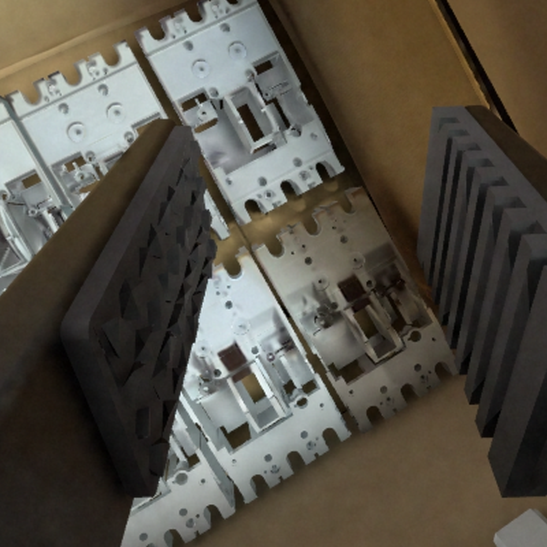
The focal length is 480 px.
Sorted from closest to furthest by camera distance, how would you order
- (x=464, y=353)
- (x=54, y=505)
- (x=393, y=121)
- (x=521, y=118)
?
1. (x=54, y=505)
2. (x=464, y=353)
3. (x=521, y=118)
4. (x=393, y=121)

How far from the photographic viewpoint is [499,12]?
13.5 centimetres

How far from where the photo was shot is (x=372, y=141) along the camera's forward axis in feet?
0.89

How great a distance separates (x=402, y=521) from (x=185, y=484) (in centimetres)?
12.9

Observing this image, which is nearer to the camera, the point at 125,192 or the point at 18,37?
the point at 125,192

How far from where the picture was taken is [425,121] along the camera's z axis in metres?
0.19

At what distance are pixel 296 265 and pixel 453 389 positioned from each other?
0.12 metres

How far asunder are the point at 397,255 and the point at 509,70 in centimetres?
15.3

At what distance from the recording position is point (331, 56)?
0.26 m

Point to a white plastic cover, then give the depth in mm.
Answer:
(104, 133), 278 mm

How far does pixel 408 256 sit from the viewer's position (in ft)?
1.04

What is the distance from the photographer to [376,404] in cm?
29.7

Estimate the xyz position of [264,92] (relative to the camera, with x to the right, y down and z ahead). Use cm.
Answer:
(-0.5, -11.5, 29.3)

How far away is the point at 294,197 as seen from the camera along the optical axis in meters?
0.32

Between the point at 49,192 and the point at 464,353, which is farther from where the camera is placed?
the point at 49,192

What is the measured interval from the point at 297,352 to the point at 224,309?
59 mm

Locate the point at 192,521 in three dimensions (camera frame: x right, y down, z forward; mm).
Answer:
(-46, 142, 298)

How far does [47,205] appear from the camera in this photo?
0.29 m
